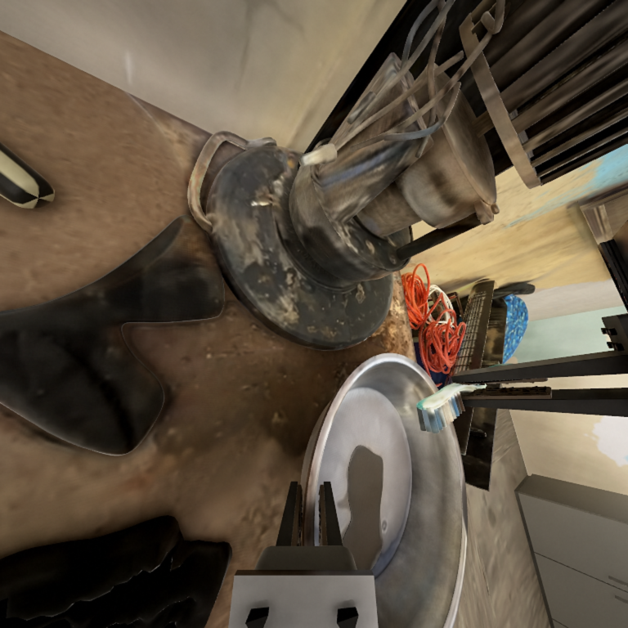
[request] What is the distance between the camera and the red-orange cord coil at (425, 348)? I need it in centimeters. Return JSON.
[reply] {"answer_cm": 58.1}
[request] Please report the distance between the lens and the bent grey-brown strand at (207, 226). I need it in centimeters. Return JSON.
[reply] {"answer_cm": 18.3}
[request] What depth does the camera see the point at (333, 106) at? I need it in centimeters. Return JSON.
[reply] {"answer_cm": 26.0}
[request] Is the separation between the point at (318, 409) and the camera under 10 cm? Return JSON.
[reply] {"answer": false}
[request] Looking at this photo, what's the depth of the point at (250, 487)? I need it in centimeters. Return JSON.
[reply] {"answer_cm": 16.2}
